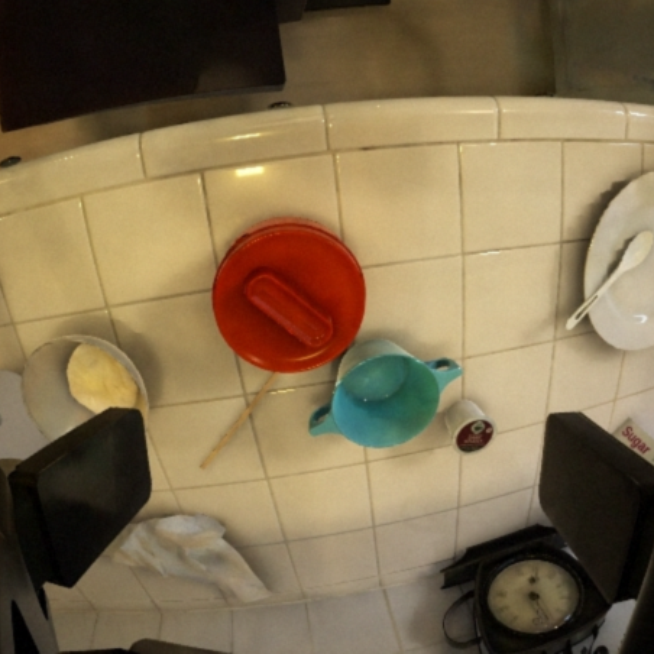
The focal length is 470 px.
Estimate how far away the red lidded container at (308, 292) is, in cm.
37.1
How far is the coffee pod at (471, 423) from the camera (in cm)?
48.0
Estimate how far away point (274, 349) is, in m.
0.370
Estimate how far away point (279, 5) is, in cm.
84.2
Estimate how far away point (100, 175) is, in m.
0.343
